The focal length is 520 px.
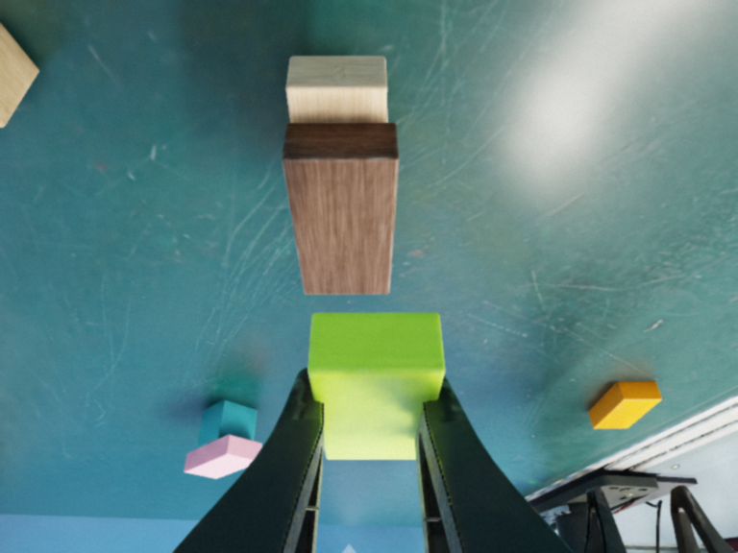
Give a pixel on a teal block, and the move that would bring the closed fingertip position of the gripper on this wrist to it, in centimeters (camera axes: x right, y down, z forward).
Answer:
[216, 424], offset (-11.2, 8.3, 25.6)

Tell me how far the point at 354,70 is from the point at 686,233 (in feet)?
0.621

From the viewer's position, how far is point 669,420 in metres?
0.434

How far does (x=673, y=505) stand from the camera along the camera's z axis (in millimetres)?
367

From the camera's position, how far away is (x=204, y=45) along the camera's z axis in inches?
6.39

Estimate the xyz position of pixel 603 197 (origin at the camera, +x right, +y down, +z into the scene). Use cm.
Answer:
(9.9, -3.4, 21.9)

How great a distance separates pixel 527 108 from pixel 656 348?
22.2 cm

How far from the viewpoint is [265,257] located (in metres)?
0.249

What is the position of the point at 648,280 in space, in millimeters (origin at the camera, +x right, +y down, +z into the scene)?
(145, 2, 269)

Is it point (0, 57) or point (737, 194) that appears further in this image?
point (737, 194)

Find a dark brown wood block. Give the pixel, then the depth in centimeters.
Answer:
(332,176), 12.8 centimeters

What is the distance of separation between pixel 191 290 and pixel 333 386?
7.69 inches

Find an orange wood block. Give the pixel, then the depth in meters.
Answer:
(611,408), 0.376 meters

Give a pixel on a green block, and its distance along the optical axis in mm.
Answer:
(380,409), 104 mm

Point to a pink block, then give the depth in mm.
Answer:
(217, 466), 372 mm

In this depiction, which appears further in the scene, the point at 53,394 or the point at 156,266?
the point at 53,394

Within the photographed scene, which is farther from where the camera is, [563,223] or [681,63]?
[563,223]

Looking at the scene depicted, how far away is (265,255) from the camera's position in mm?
248

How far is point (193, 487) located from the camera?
0.583m

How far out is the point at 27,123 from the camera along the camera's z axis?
0.606 ft

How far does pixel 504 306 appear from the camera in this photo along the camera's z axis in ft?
0.944

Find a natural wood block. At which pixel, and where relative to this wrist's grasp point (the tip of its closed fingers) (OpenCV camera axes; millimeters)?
[340,77], offset (-8, -73, 7)

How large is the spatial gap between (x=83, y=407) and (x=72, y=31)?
320 millimetres
